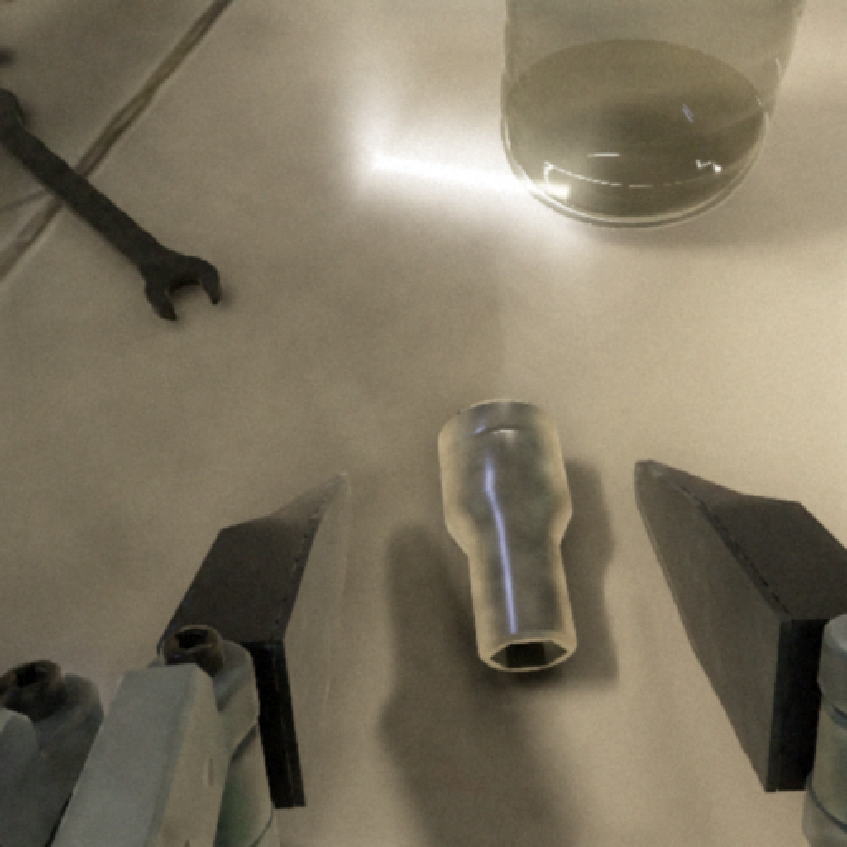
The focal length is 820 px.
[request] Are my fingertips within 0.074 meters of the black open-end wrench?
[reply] No
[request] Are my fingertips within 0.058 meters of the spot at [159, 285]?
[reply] No
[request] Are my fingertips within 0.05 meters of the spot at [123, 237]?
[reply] No
